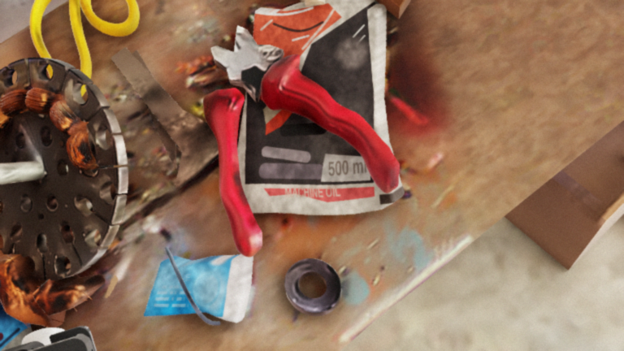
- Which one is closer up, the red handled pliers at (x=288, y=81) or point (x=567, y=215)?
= red handled pliers at (x=288, y=81)
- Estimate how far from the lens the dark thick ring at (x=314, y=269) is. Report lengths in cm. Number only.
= 49
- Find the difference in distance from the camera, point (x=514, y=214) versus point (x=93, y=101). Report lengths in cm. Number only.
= 56
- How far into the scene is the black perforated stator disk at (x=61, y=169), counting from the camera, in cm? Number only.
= 48
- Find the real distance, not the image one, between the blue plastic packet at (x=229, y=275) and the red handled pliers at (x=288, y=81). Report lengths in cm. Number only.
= 14
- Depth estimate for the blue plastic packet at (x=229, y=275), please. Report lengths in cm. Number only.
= 49
